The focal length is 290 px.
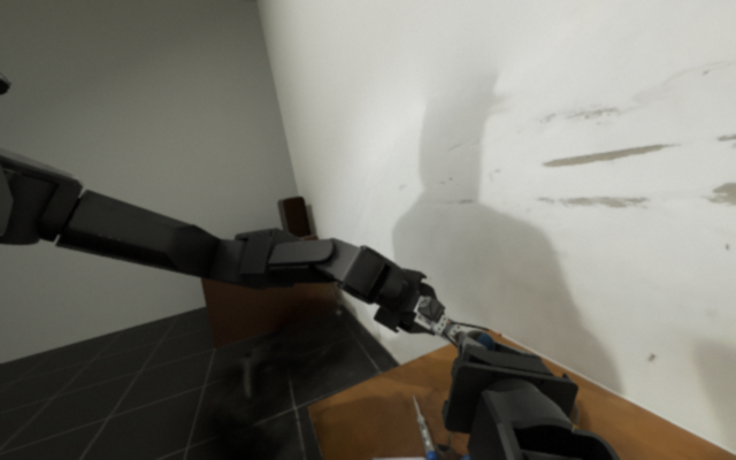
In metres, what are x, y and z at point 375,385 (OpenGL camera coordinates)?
(0.014, -0.301, -0.556)

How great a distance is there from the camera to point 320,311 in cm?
203.8

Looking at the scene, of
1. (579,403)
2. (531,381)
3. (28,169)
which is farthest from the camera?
(579,403)

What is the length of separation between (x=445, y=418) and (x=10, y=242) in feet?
1.81

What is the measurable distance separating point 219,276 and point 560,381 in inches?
22.53

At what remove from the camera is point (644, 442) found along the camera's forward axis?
37.2cm

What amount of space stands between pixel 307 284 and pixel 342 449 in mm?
1685

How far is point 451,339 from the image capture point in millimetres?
472

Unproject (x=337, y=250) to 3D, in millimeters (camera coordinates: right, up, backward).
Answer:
(-49, -32, -458)

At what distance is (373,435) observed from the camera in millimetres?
447

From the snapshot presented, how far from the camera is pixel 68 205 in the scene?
397 millimetres

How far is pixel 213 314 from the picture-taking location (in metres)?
1.84

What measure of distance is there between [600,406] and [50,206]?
2.736 ft

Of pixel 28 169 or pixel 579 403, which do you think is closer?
pixel 28 169

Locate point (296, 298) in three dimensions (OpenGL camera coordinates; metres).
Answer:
(-0.504, -0.480, -2.017)

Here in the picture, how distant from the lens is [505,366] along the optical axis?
253mm

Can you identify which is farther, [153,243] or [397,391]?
[397,391]

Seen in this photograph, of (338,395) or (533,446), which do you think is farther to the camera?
(338,395)

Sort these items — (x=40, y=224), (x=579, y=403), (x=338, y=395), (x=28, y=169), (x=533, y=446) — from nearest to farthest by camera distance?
(x=533, y=446) → (x=28, y=169) → (x=40, y=224) → (x=579, y=403) → (x=338, y=395)

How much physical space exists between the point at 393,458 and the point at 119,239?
51.1 centimetres

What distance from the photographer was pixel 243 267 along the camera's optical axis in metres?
0.56

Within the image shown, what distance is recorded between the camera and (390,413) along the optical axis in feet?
1.59

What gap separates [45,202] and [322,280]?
39.1 cm
